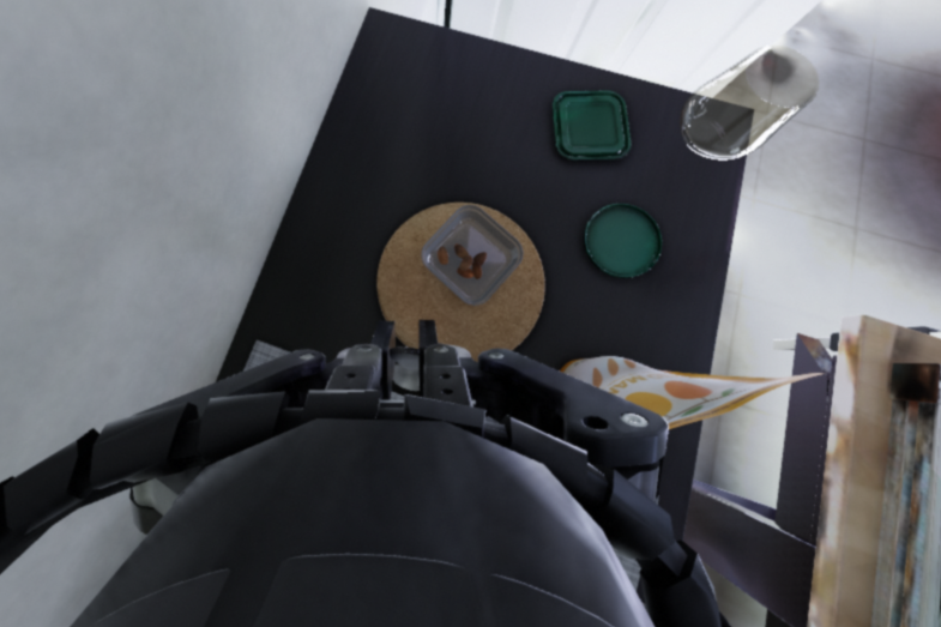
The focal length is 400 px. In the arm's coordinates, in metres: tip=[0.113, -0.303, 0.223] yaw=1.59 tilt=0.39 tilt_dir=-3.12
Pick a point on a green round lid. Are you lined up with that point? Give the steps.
Green round lid: pixel (616, 240)
Spot straight below the gripper: (415, 350)
Offset right in the image ~ 0.228 m
Offset up in the image ~ 0.123 m
Image right, in the arm's axes = (cos(yaw), sin(yaw)) = (cos(1.59), sin(1.59)) = (-0.019, 1.000)
Image up, in the arm's axes = (-sin(yaw), cos(yaw)) = (-1.000, -0.019)
Move = offset right * image right + offset up * image up = 0.228 * (-0.019, 1.000) + 0.123 * (-1.000, -0.019) = (-0.127, 0.226) m
Goal = tip + move = (0.113, -0.303) + (-0.127, 0.226) = (-0.014, -0.077) m
Length of the move = sqrt((-0.127)**2 + 0.226**2) = 0.259 m
Lined up (within 0.02 m)? 0.259 >= 0.02, so no
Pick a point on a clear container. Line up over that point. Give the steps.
Clear container: pixel (484, 236)
Spot straight below the gripper: (415, 350)
Offset right in the image ~ 0.077 m
Offset up in the image ~ 0.125 m
Image right, in the arm's axes = (cos(yaw), sin(yaw)) = (cos(1.59), sin(1.59)) = (-0.019, 1.000)
Image up, in the arm's axes = (-sin(yaw), cos(yaw)) = (-1.000, -0.019)
Move = offset right * image right + offset up * image up = 0.077 * (-0.019, 1.000) + 0.125 * (-1.000, -0.019) = (-0.126, 0.075) m
Goal = tip + move = (0.113, -0.303) + (-0.126, 0.075) = (-0.013, -0.228) m
Length of the move = sqrt((-0.126)**2 + 0.075**2) = 0.147 m
Lined up to begin with (within 0.02 m)? 0.147 >= 0.02, so no
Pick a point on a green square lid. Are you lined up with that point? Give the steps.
Green square lid: pixel (580, 132)
Spot straight below the gripper: (415, 350)
Offset right in the image ~ 0.198 m
Offset up in the image ~ 0.256 m
Image right, in the arm's axes = (cos(yaw), sin(yaw)) = (cos(1.59), sin(1.59)) = (-0.019, 1.000)
Image up, in the arm's axes = (-sin(yaw), cos(yaw)) = (-1.000, -0.019)
Move = offset right * image right + offset up * image up = 0.198 * (-0.019, 1.000) + 0.256 * (-1.000, -0.019) = (-0.260, 0.193) m
Goal = tip + move = (0.113, -0.303) + (-0.260, 0.193) = (-0.147, -0.110) m
Length of the move = sqrt((-0.260)**2 + 0.193**2) = 0.324 m
Lined up (within 0.02 m)? 0.324 >= 0.02, so no
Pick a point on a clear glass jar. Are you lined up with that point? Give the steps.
Clear glass jar: pixel (735, 96)
Spot straight below the gripper: (415, 350)
Offset right in the image ~ 0.313 m
Offset up in the image ~ 0.240 m
Image right, in the arm's axes = (cos(yaw), sin(yaw)) = (cos(1.59), sin(1.59)) = (-0.019, 1.000)
Image up, in the arm's axes = (-sin(yaw), cos(yaw)) = (-1.000, -0.019)
Move = offset right * image right + offset up * image up = 0.313 * (-0.019, 1.000) + 0.240 * (-1.000, -0.019) = (-0.246, 0.308) m
Goal = tip + move = (0.113, -0.303) + (-0.246, 0.308) = (-0.133, 0.005) m
Length of the move = sqrt((-0.246)**2 + 0.308**2) = 0.394 m
Lined up (within 0.02 m)? 0.394 >= 0.02, so no
